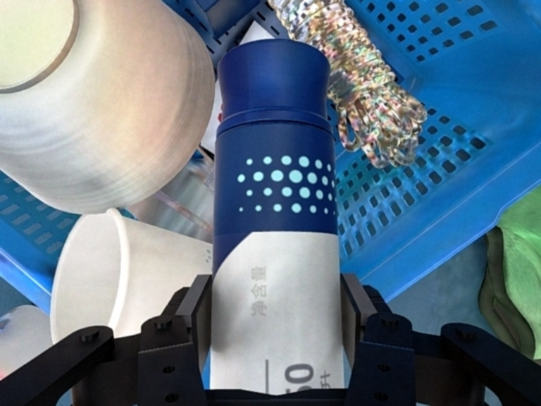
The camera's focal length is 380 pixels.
Input: Along the viewing direction, how far away is point (127, 254), in centimetres? Leave out the unit.
Output: 16.1
Input: What's the depth to the white bottle at (263, 161), in centimetres? Leave out the unit.
Output: 13.1
Input: From this vantage point, how far off is point (540, 168), in centimetres? Leave out the unit.
Output: 14.3
Input: Checking: how far is point (67, 62) from my camera right now, in centimetres? Leave out the unit.
Output: 13.9
Input: What's the z-distance of point (289, 254) from the camera, in centimetres? Leave out the unit.
Output: 12.6
Input: Can you tell how far point (535, 84) is from the camera, in centimetres? Leave out the unit.
Output: 14.8
